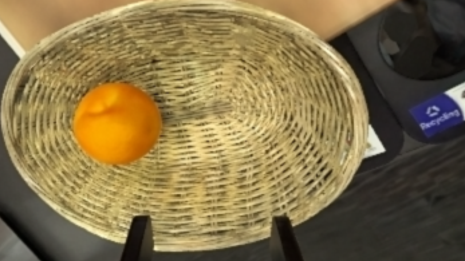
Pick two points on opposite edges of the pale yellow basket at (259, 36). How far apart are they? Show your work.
Real span: about 23.3 cm
Opposite edges: (1, 124), (368, 124)
Span in pixels = 368 - 1 = 367 px
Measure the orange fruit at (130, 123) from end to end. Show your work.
Real span: about 5.6 cm
Opposite edges: (74, 123), (162, 123)
Span in pixels = 162 - 74 = 88 px
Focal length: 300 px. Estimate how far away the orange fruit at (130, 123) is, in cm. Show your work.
Depth = focal length * real span / span in pixels = 300 * 5.6 / 88 = 19.1 cm
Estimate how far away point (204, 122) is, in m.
0.22
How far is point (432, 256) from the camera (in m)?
1.34
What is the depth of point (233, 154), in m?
0.23
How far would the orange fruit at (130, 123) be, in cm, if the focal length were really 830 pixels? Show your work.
Depth = focal length * real span / span in pixels = 830 * 5.6 / 88 = 52.8 cm
